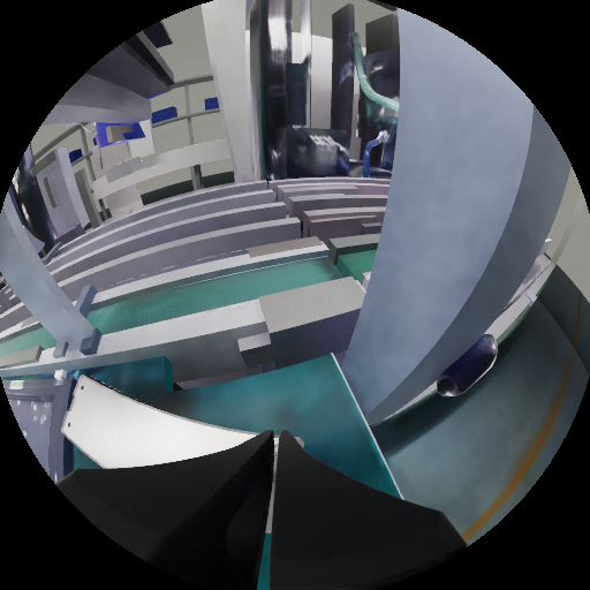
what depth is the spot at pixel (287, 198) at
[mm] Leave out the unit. 378
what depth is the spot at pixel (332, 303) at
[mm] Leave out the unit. 157
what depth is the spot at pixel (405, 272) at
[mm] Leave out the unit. 65
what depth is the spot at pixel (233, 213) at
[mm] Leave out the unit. 317
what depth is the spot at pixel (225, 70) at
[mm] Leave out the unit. 271
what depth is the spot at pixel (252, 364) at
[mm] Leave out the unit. 161
